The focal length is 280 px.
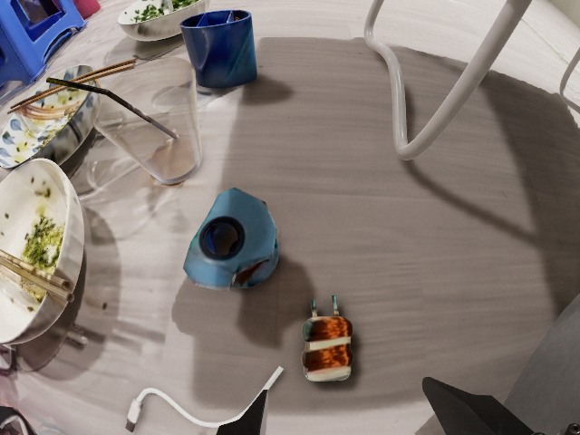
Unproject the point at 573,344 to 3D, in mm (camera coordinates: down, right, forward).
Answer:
(75, 167, 90)

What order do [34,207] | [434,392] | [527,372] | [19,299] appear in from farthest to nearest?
[34,207] > [19,299] > [527,372] > [434,392]

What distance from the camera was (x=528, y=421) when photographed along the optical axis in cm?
8.0

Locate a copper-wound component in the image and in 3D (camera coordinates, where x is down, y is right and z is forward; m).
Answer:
(335, 333), at (0.086, 0.034, 0.193)

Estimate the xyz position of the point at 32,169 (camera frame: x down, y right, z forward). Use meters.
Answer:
(-0.056, -0.298, 0.221)

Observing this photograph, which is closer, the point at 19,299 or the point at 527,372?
the point at 527,372

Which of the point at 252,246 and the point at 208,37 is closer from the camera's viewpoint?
the point at 252,246

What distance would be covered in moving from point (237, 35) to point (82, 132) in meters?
0.220

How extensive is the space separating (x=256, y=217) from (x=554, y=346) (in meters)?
0.227

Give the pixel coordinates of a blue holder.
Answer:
(222, 48)

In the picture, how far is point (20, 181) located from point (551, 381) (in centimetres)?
50.9

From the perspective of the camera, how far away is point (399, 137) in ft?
0.922

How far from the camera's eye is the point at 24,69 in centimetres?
36.4

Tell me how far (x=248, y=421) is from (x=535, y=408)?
15.3 centimetres

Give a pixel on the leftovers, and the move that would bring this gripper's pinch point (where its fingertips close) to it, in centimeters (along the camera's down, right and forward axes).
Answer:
[30, 251], offset (-3.3, -32.9, 12.2)

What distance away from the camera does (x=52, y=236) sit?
233 mm

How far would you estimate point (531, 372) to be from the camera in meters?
0.109

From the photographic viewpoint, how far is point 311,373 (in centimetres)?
18.1

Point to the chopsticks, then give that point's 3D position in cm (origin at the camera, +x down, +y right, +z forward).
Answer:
[63, 285], at (5.0, -16.6, 15.3)

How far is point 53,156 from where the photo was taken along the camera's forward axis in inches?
9.38

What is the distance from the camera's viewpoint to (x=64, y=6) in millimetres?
414
